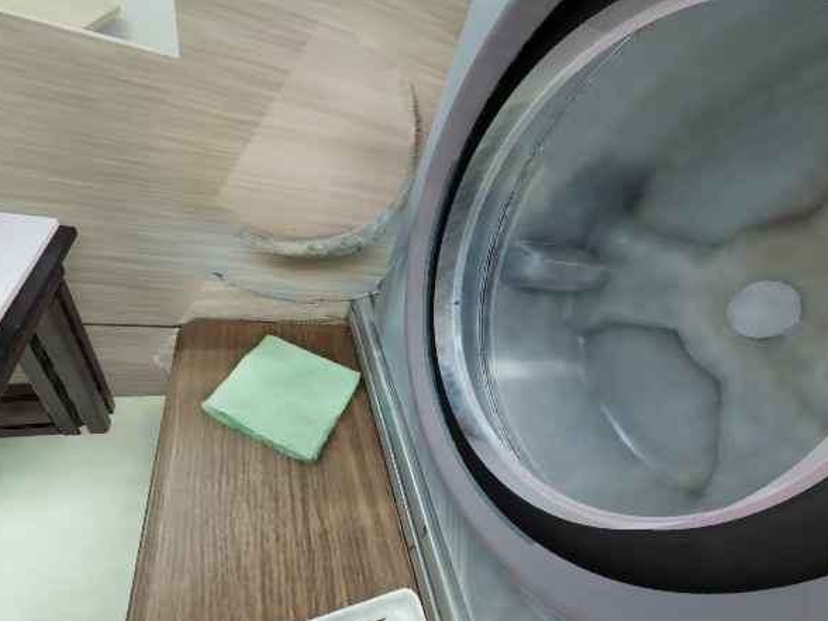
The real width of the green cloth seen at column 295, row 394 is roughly 10 cm.
